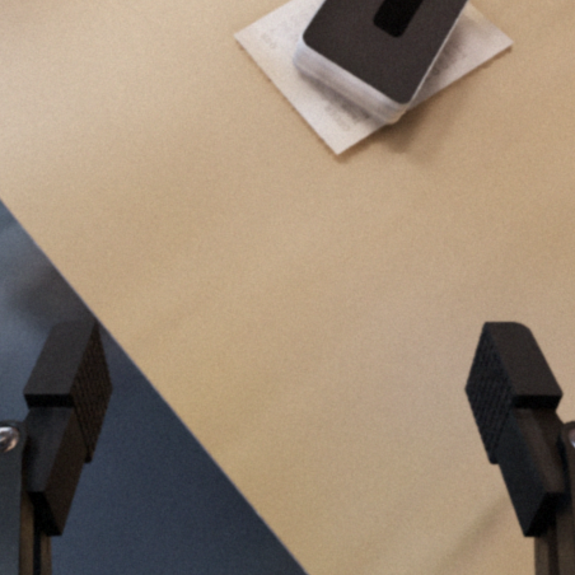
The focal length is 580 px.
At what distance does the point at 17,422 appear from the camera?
0.087m

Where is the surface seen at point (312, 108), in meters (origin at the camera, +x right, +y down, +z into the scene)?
(0.011, -0.084, 0.276)

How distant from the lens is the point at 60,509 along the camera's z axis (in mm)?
88

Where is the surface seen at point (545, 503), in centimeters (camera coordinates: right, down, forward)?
(3.7, 3.1, 8.5)

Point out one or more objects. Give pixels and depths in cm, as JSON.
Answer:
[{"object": "white paper slip", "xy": [328, 116], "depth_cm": 27.7}]

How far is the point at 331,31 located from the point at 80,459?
230 millimetres

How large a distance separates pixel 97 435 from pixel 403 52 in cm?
23.3

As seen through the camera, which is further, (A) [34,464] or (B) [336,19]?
(B) [336,19]

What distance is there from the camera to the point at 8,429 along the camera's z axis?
0.086 meters

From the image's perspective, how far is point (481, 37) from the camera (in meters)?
0.309

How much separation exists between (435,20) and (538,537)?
25.4 cm

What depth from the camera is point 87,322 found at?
10.5cm

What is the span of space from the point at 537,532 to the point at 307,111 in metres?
0.223

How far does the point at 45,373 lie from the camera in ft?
0.312

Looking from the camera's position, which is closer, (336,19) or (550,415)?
(550,415)

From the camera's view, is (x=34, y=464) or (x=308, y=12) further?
(x=308, y=12)

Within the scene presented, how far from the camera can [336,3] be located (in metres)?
0.271

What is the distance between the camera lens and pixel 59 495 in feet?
0.286
